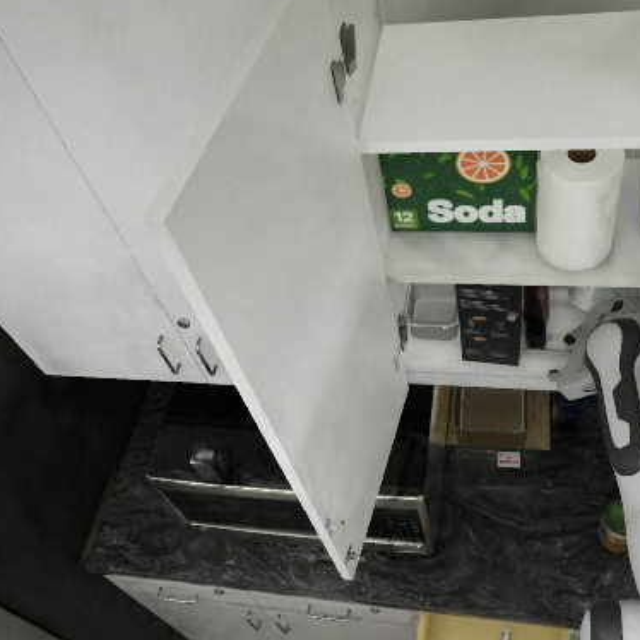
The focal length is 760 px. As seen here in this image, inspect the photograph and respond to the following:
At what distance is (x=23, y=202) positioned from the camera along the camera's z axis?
1238 millimetres

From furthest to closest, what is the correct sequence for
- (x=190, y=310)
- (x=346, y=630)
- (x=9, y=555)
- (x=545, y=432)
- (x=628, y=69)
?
(x=346, y=630) > (x=545, y=432) > (x=9, y=555) > (x=190, y=310) > (x=628, y=69)

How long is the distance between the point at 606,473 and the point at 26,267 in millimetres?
1365

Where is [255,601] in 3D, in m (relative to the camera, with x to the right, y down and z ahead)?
(-0.163, 0.722, 1.975)

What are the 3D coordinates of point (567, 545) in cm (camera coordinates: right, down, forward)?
(56.7, 51.5, 173.3)

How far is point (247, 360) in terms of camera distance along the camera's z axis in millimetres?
793

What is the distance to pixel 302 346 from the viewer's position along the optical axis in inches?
36.83

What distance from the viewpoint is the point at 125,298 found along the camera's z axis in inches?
55.84

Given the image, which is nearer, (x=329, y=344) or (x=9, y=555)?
(x=329, y=344)

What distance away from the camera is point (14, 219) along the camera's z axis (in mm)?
1280

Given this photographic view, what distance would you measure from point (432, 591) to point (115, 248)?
3.433 ft

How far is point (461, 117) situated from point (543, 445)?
3.598ft

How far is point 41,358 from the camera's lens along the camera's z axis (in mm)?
1676

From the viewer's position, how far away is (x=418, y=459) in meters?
1.555

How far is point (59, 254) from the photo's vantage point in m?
1.338

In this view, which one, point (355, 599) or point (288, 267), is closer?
point (288, 267)

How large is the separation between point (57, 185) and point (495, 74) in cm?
67.6
